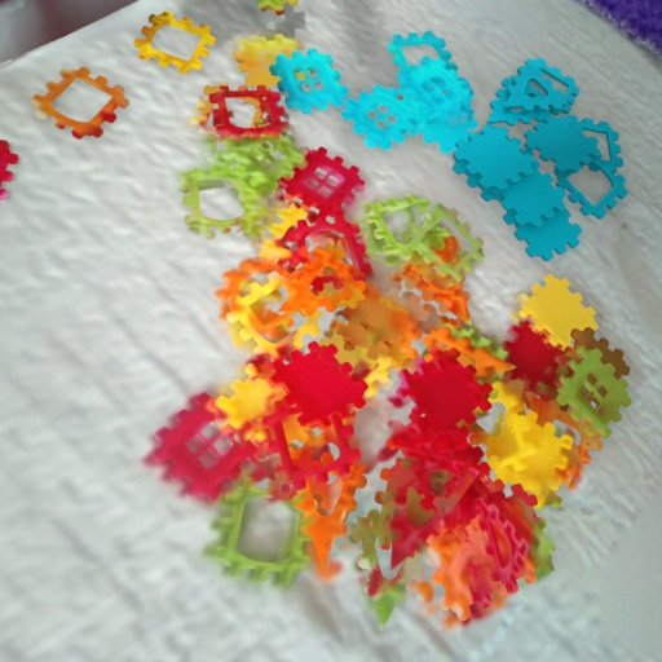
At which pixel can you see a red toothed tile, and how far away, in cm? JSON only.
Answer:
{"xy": [458, 387], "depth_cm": 32.9}

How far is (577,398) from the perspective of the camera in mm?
343

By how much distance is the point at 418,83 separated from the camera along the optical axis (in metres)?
0.418

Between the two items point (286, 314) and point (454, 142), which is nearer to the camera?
point (286, 314)

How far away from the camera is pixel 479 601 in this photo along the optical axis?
0.968 ft

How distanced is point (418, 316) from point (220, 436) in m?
0.153

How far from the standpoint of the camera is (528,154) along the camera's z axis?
0.408 m

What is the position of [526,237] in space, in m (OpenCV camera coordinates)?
(0.151, -0.072, 0.392)

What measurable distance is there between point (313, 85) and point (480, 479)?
31.8cm

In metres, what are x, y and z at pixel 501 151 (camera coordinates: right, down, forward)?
(0.135, -0.142, 0.406)

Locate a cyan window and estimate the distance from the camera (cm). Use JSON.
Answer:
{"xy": [420, 78], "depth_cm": 42.1}

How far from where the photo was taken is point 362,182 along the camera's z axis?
15.14 inches

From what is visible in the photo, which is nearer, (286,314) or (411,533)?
(411,533)

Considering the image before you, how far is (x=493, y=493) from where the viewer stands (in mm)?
311

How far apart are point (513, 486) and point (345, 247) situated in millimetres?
193

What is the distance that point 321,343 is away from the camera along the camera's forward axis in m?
0.336

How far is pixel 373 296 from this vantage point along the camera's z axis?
1.146ft

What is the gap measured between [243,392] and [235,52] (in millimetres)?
276

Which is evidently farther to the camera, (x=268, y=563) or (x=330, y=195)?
(x=330, y=195)
